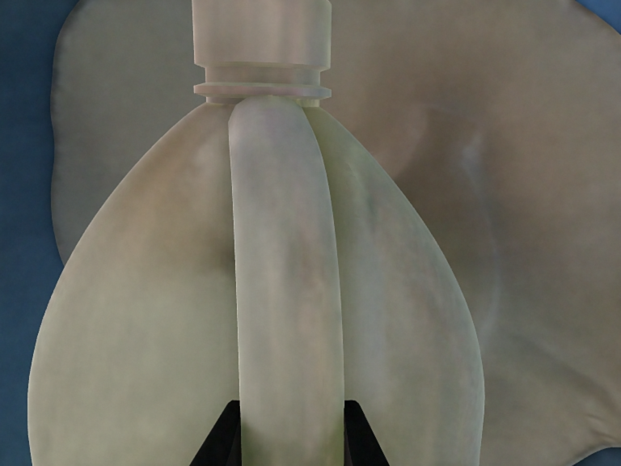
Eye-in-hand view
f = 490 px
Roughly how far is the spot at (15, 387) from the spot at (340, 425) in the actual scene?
29.8 cm
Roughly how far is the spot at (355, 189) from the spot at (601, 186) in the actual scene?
20.4 cm
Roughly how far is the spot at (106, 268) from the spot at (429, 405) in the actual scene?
9.2 cm
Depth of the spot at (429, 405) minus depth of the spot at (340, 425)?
3.2 cm
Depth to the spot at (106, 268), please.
12.1 cm
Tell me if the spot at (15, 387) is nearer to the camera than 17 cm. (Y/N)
N
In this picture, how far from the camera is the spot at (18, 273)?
31.6 cm
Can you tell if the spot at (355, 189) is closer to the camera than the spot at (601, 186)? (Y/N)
Y
